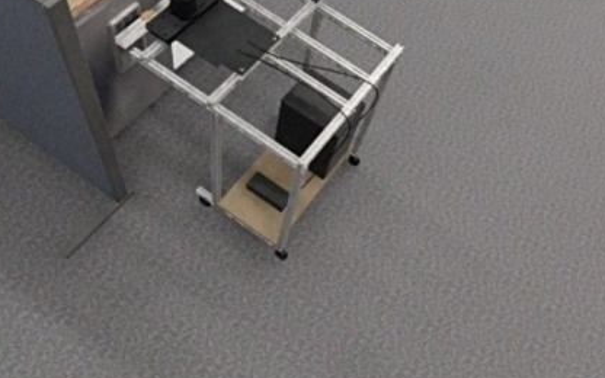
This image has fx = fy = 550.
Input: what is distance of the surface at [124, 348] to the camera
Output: 1.57 m
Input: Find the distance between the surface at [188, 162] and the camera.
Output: 1.86 m
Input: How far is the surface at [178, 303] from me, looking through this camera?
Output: 1.64 m
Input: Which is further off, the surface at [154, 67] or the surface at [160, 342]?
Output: The surface at [160, 342]
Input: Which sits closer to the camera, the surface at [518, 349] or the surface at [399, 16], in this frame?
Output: The surface at [518, 349]
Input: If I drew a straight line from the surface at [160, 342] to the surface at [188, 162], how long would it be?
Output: 0.59 m
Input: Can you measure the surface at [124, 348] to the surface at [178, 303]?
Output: 0.19 m
